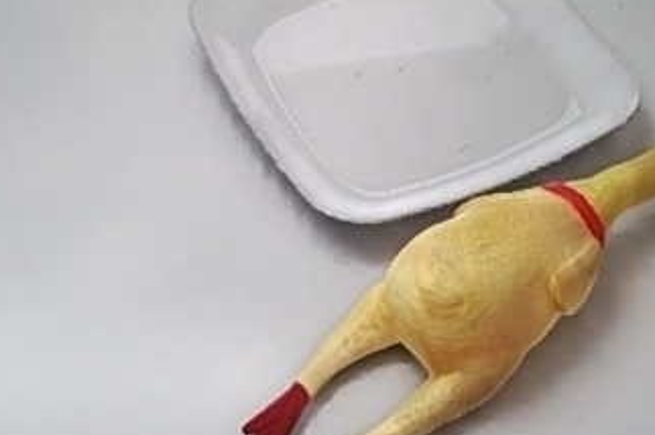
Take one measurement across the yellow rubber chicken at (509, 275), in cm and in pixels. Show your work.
Real span ~ 8.4 cm
Edges: (455, 211), (552, 327)
Span in pixels = sqrt((552 - 455)**2 + (327 - 211)**2) = 151 px
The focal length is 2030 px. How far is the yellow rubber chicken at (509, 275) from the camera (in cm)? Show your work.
Depth = focal length * real span / span in pixels = 2030 * 8.4 / 151 = 112.9 cm
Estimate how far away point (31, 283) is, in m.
1.164
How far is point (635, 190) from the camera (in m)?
1.163
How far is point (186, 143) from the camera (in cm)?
124.2
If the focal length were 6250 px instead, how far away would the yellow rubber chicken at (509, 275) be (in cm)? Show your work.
Depth = focal length * real span / span in pixels = 6250 * 8.4 / 151 = 347.7 cm
